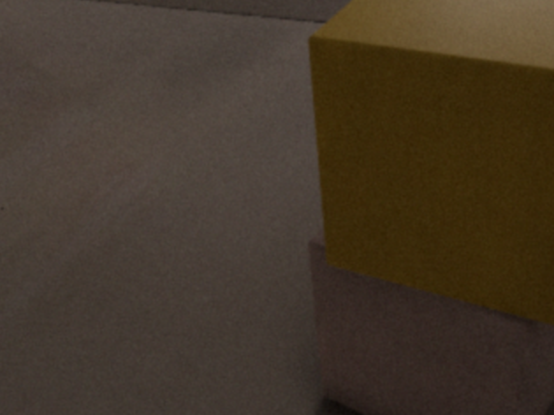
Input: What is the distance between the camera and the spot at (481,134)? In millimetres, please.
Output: ~148 mm
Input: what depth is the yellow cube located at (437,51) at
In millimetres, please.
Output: ~145 mm
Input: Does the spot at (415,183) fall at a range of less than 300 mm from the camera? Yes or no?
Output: yes
